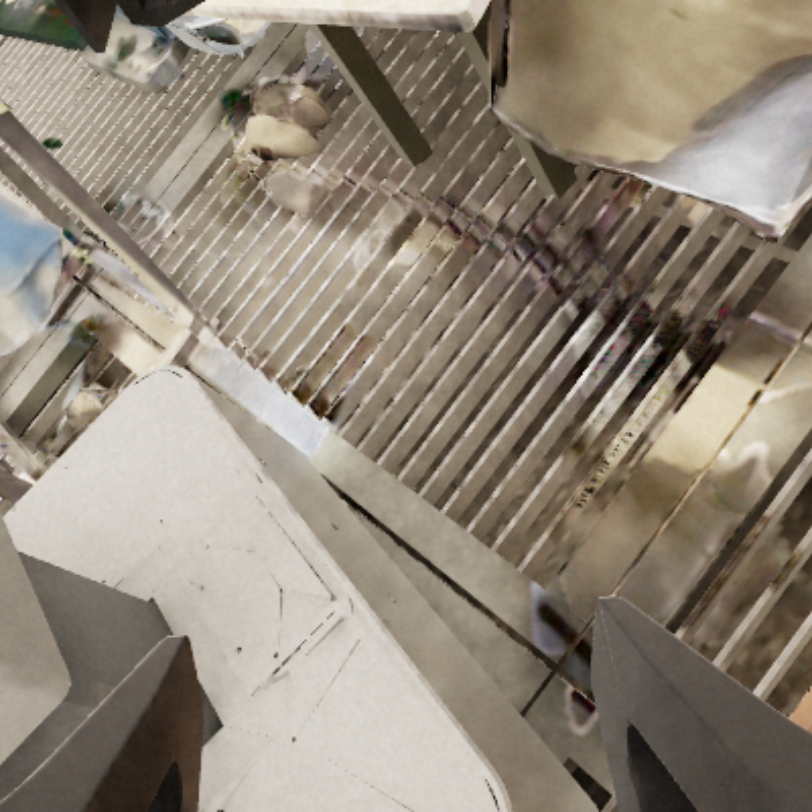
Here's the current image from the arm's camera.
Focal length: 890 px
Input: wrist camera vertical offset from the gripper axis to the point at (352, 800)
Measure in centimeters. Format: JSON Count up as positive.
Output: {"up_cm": -36.4}
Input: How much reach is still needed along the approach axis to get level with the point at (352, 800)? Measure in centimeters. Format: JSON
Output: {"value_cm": 25.5}
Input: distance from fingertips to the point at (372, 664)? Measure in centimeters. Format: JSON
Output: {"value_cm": 45.0}
